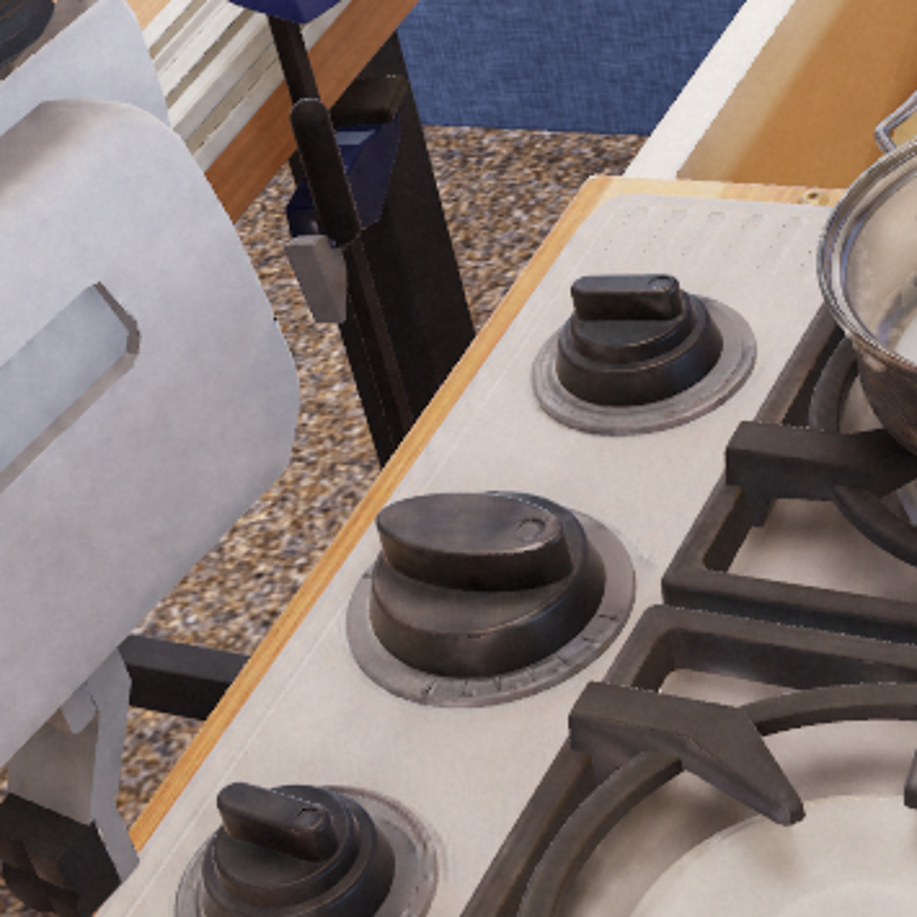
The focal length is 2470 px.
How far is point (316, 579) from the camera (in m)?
0.537
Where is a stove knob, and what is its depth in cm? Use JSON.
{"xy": [308, 900], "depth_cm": 43.4}
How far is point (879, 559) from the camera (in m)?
0.475
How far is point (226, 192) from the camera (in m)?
0.701
